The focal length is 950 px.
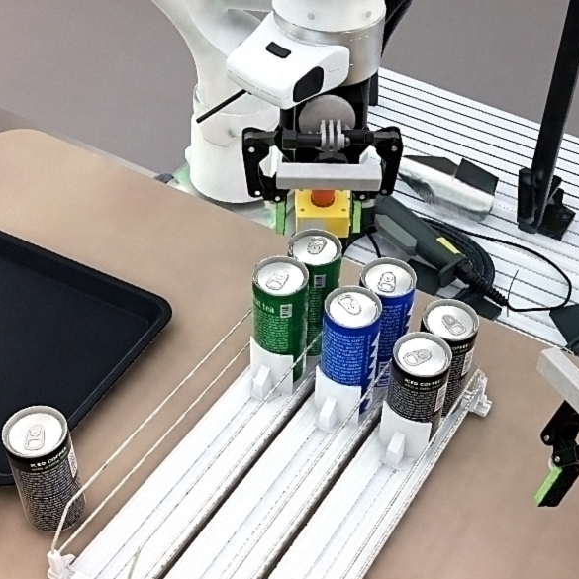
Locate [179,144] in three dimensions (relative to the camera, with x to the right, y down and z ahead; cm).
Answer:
(-32.0, -42.1, 279.5)

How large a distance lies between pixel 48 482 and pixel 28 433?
0.149 ft

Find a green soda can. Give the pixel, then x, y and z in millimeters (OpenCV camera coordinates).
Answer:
[280, 309], at (-8, 18, 880)

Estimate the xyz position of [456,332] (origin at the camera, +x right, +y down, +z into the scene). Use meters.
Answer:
(0.152, 0.039, 0.862)

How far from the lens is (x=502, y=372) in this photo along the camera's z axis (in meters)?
0.995

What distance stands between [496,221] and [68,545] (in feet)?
2.727

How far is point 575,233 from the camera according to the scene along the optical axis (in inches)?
55.19

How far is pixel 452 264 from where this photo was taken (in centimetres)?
127.2

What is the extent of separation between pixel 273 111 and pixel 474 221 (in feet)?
1.117

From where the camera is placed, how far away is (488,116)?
5.310ft

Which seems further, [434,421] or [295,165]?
[434,421]

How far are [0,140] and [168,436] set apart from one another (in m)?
0.554

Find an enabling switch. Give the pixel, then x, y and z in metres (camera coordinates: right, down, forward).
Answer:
[454, 266], at (0.222, -0.031, 1.275)

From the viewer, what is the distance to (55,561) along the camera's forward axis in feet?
2.596

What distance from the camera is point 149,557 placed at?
2.702 ft

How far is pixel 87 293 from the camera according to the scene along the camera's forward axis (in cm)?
106.5

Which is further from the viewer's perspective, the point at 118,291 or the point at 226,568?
the point at 118,291

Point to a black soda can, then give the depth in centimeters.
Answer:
(408, 386), 83.6 centimeters

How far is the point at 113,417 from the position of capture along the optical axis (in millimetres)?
947

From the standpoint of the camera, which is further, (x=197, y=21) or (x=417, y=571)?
(x=197, y=21)
